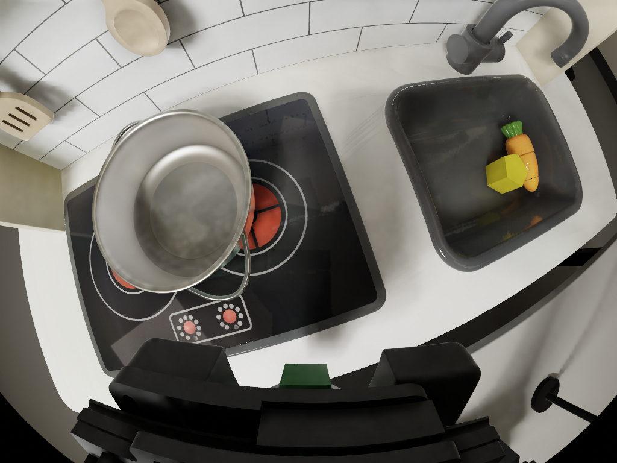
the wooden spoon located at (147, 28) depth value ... 107 mm
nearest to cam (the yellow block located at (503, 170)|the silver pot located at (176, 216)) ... the silver pot
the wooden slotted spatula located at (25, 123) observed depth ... 111 mm
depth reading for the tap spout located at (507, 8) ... 128 mm
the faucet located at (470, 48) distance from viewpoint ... 185 mm
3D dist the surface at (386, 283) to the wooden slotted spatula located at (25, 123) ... 308 mm
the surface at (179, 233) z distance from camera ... 201 mm
